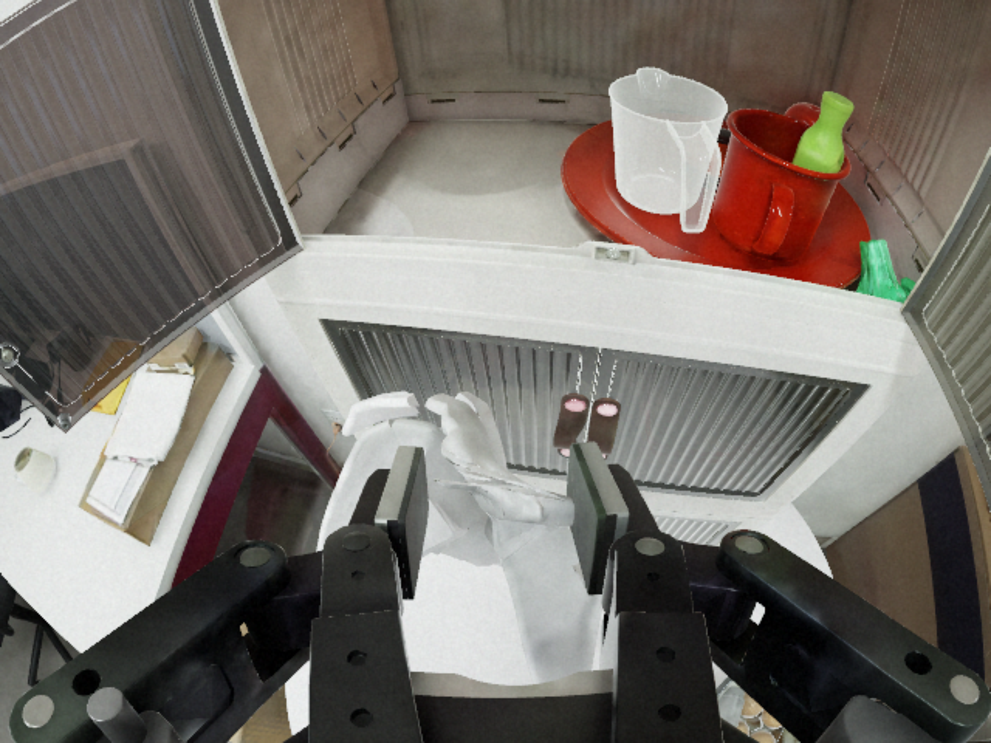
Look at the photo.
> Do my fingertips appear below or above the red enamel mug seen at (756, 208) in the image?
The fingertips appear below the red enamel mug seen at (756, 208) in the image.
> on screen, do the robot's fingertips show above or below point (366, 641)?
The robot's fingertips appear above point (366, 641) in the frame.
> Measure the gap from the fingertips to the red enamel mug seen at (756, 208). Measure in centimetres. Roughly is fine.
My estimate: 25 centimetres.
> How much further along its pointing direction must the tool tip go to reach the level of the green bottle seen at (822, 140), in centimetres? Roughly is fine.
Approximately 14 centimetres.
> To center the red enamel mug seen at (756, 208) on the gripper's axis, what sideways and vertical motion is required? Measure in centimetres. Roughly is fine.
It's 17 centimetres right and 8 centimetres up.
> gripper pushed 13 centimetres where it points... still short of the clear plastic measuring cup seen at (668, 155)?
yes
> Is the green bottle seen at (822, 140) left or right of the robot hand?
Right, as far as I can tell.
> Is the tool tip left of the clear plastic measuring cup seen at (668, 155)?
yes
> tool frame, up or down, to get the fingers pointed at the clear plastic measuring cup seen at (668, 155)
It's up in the gripper's frame.
